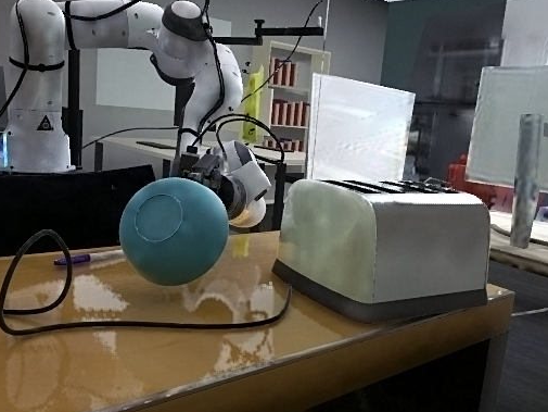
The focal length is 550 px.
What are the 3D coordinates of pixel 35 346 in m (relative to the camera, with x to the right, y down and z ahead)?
(-0.269, 0.158, 0.622)

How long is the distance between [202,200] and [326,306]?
24.1cm

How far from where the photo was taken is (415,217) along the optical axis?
31.34 inches

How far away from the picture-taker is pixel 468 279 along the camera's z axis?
0.86m

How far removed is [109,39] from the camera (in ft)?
4.24

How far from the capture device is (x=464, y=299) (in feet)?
2.83

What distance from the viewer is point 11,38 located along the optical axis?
3.916ft

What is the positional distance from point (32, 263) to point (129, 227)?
23.3 cm

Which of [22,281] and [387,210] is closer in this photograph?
[387,210]

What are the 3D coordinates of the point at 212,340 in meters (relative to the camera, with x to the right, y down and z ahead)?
(-0.076, 0.166, 0.675)

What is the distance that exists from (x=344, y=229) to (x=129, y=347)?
1.105 feet

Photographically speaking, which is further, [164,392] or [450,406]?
[450,406]

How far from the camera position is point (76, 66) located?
67.60 inches

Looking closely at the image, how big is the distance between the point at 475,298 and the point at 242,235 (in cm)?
54.8

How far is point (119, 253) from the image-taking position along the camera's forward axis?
99.5 cm

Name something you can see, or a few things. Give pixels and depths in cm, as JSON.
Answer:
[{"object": "teal bowl", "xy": [186, 221], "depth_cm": 78.2}]

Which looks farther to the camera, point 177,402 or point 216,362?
point 216,362

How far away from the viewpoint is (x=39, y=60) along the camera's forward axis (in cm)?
120.8
